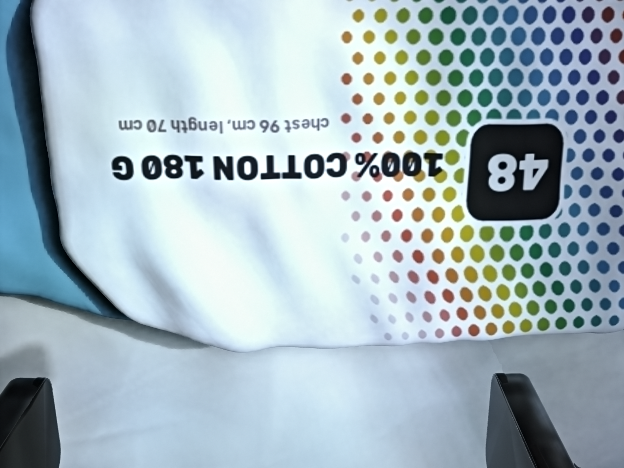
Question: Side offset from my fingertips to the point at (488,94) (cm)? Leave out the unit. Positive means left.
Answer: -7.3

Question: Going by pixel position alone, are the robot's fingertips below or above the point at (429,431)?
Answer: above

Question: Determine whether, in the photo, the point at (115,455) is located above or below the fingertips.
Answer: below

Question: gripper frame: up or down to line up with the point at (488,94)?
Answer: up

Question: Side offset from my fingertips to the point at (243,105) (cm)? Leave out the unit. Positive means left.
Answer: 1.7

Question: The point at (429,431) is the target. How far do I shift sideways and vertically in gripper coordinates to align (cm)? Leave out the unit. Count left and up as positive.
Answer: -6.8, -13.3

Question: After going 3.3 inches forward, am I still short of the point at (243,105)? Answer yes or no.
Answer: yes

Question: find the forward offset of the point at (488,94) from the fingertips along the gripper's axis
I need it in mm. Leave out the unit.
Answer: 126

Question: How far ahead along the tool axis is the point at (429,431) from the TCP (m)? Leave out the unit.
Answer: 0.166

